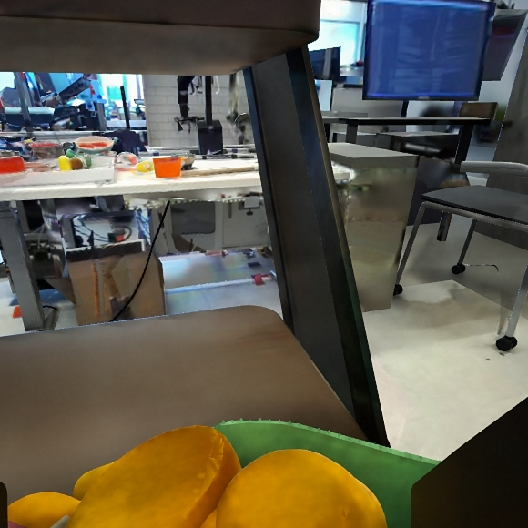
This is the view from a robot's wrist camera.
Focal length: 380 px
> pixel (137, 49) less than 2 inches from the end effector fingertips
no
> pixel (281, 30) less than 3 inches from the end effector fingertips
no
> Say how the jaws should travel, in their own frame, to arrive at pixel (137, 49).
left: 1.3 inches / up: 4.8 inches / forward: 3.1 inches
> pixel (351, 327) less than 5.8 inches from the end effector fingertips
yes
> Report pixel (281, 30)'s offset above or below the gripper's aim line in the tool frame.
up: 4.3 inches
